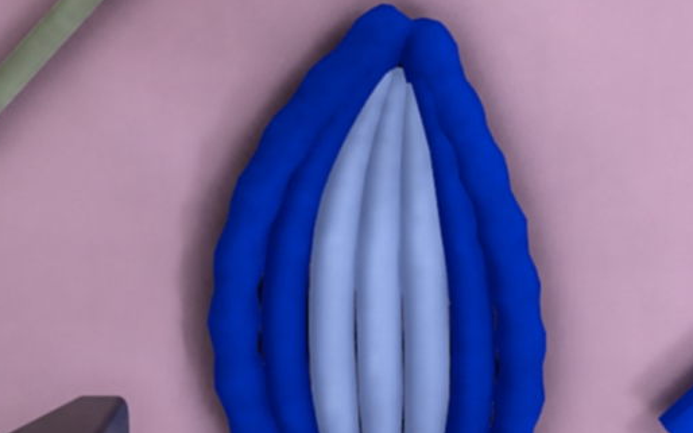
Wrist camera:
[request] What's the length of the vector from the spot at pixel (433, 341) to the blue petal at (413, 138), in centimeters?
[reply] 2.4 centimeters
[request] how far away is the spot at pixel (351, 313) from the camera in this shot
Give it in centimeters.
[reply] 14.4 centimeters
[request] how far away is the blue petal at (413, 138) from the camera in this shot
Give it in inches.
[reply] 5.4 inches
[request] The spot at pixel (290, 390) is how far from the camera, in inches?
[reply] 5.7 inches
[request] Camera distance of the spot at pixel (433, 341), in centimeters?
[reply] 14.4 centimeters
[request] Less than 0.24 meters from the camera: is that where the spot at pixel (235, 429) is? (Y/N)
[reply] Y
